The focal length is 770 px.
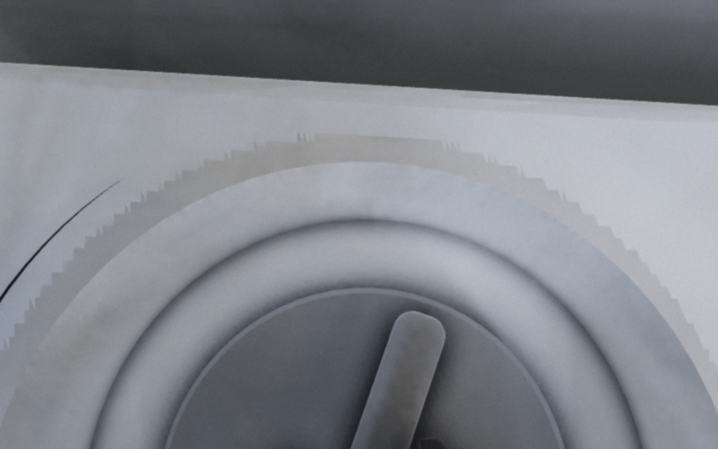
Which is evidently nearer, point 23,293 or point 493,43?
point 23,293

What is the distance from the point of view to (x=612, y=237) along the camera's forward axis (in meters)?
0.11

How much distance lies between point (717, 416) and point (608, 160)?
0.121 ft

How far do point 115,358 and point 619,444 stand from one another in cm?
8.8

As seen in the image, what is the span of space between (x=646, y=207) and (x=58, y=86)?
0.09m

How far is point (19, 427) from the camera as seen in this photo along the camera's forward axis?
0.11 metres

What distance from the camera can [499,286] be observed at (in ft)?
0.46

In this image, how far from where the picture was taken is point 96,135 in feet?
0.36

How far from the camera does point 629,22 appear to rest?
0.14m

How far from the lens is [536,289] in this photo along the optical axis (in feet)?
0.46

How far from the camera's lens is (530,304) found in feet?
0.45

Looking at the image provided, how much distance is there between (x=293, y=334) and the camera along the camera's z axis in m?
0.13

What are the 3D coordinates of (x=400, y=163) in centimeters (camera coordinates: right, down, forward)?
(0.6, -0.9, 10.9)

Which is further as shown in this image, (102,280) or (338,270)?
(338,270)

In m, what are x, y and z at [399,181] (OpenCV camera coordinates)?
(0.006, -0.007, 0.117)

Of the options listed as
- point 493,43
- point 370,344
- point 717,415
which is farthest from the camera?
point 493,43

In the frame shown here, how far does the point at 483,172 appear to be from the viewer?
108 millimetres

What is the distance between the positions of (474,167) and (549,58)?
61 mm

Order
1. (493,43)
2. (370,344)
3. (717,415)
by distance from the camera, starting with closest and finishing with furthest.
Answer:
1. (717,415)
2. (370,344)
3. (493,43)

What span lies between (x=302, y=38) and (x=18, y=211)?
71 mm

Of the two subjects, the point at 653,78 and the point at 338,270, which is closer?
the point at 338,270

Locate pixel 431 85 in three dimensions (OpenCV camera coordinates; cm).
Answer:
(1.7, -3.2, 17.7)
